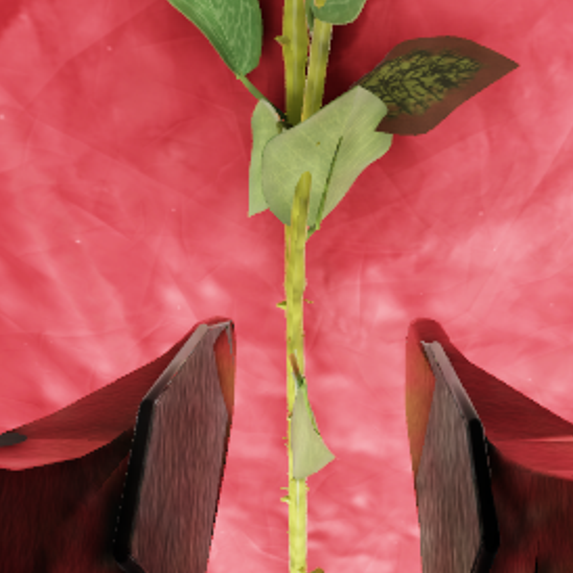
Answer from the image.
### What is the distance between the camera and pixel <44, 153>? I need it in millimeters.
164

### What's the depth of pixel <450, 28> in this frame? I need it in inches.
5.6

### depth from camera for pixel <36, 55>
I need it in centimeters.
15.2

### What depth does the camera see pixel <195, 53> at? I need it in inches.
5.9

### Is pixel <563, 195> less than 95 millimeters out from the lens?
no

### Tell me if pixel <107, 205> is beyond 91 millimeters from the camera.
yes

